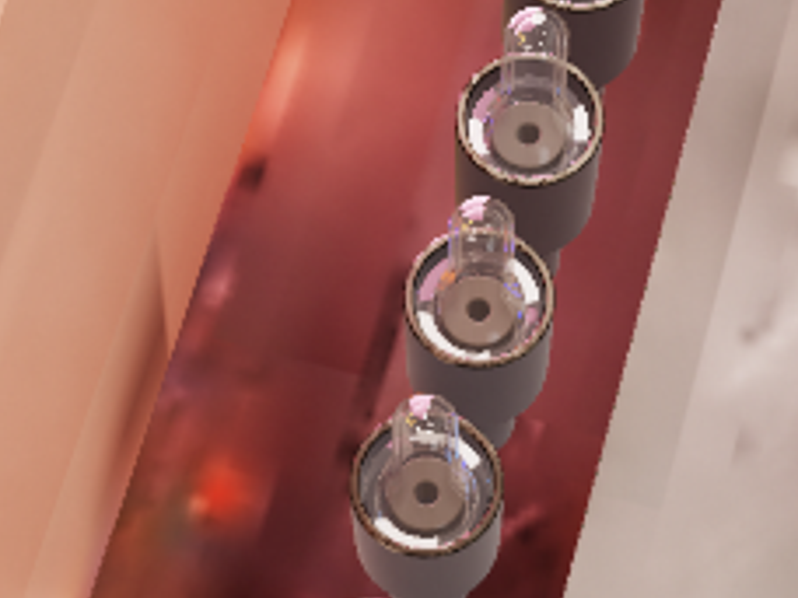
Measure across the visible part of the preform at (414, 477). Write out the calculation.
True size ≈ 3.0 cm
Opposite edges: (367, 503), (471, 447)
Size in pixels = √((471 - 367)² + (503 - 447)²) = 118 px
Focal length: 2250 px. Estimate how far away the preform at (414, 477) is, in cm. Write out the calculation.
Distance from the camera = focal length × true size / size in pixels = 2250 × 3.0 / 118 = 57.2 cm
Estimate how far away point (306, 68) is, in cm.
71.2
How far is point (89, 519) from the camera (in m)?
0.557
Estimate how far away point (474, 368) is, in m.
0.571
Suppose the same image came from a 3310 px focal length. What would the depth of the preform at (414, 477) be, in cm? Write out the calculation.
Distance from the camera = focal length × true size / size in pixels = 3310 × 3.0 / 118 = 84.2 cm
